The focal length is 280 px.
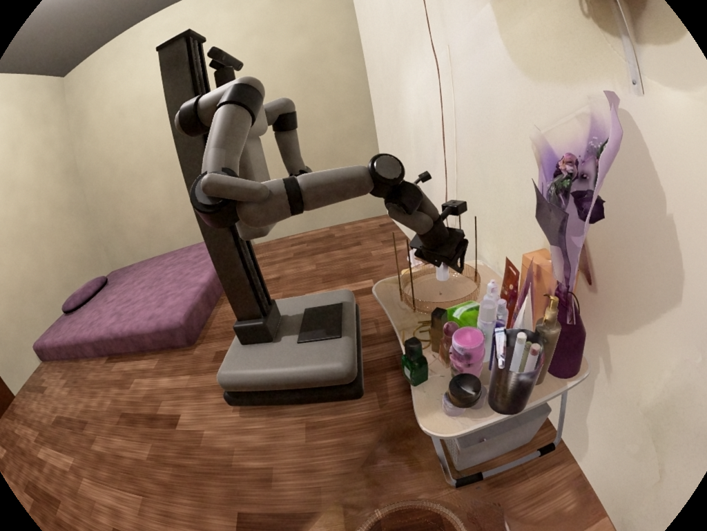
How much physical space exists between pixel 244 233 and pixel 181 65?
53.7 centimetres

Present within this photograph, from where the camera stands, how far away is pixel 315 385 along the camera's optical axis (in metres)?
0.779

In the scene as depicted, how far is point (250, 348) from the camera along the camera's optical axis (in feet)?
2.942

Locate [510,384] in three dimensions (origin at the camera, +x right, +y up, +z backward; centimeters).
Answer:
(25.8, -19.6, -38.5)

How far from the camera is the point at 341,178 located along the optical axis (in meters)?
0.431

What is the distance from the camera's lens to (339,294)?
3.652ft

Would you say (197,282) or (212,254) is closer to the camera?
(212,254)

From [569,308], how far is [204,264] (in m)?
2.051

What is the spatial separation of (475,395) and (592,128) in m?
0.532

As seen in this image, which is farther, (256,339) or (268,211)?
(256,339)

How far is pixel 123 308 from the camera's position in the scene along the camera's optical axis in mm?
1430

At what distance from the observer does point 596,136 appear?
0.336 meters

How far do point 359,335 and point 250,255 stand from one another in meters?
0.482

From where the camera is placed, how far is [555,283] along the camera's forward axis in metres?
0.476

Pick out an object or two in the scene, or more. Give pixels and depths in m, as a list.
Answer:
- green bottle (417,369): 0.517 m
- purple flower bouquet (572,201): 0.421 m

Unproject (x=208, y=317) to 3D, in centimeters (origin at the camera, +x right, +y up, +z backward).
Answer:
(-85.0, -30.1, -148.0)

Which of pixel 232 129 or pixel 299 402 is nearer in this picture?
pixel 232 129

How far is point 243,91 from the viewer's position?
1.469 ft
